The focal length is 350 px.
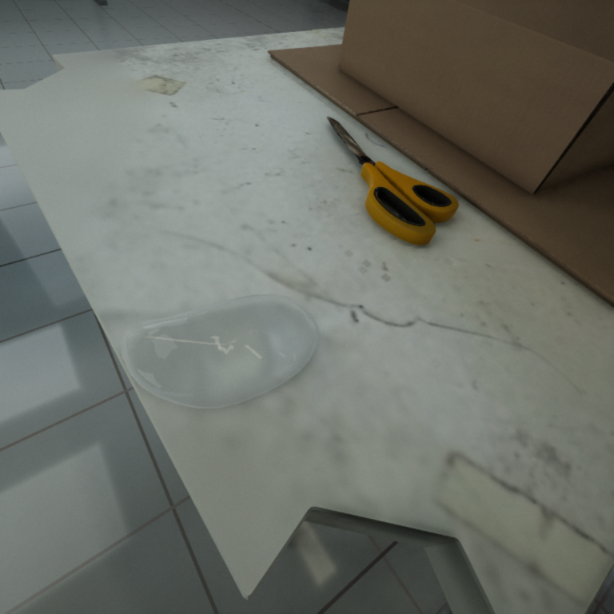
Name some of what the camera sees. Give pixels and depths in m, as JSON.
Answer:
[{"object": "yellow handled scissors", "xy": [392, 185], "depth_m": 0.333}, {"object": "flat brown cardboard", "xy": [583, 220], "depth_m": 0.333}]

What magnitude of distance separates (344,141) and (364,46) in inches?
7.20

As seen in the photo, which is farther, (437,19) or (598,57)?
(437,19)

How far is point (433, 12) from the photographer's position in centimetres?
36.7

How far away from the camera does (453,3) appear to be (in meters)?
0.348

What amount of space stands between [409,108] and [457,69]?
7.1 cm

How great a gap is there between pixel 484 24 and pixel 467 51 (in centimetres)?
2.4

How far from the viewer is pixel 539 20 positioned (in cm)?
29.7

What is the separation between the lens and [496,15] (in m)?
0.322

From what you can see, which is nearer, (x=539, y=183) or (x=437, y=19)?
(x=539, y=183)

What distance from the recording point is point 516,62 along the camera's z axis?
32.1 cm

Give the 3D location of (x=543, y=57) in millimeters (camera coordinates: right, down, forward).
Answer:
(205, -216, 304)

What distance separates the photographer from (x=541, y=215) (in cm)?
33.0

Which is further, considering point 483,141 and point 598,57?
point 483,141

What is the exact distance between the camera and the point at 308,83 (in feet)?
1.563

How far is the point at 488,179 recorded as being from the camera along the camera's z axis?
1.183 feet

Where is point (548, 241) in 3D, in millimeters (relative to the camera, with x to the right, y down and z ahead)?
(211, -58, 307)

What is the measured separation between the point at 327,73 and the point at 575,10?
0.297 metres
